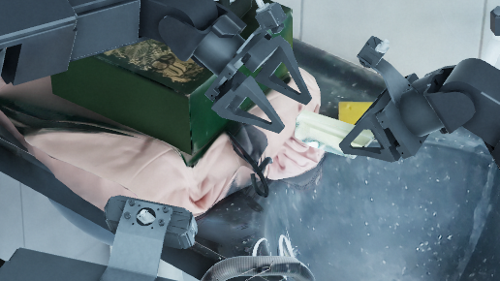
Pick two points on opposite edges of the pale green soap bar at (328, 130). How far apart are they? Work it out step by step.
Actual span ≈ 4.3 cm
Opposite edges: (322, 150), (332, 118)
Apparent span = sqrt((332 - 322)^2 + (150 - 118)^2) = 34 px
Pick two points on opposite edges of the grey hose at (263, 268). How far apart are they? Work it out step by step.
Actual span ≈ 12.7 cm
Opposite edges: (210, 268), (307, 268)
Apparent span = 307 - 210 = 97 px
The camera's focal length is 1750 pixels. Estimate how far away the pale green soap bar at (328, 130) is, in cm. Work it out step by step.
Distance from the camera = focal length * actual span / apparent span = 1750 * 4.3 / 34 = 221.3 cm
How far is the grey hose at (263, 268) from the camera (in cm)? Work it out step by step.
Distance from the camera = focal length * actual span / apparent span = 1750 * 12.7 / 97 = 229.1 cm
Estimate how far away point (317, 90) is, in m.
2.55
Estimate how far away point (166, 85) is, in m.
2.33
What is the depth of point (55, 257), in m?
1.79
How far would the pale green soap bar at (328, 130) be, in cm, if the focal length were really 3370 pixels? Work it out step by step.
Distance from the camera = focal length * actual span / apparent span = 3370 * 4.3 / 34 = 426.2 cm
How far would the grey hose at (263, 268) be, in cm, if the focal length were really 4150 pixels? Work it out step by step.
Distance from the camera = focal length * actual span / apparent span = 4150 * 12.7 / 97 = 543.4 cm
